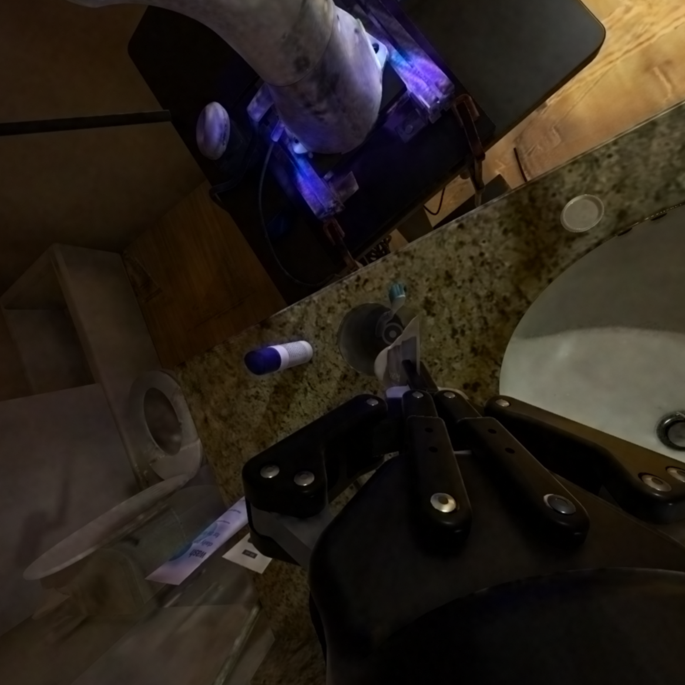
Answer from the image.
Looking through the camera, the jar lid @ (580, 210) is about thirty-four centimetres away.
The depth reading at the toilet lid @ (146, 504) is one hundred ten centimetres.
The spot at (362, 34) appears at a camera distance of forty centimetres.
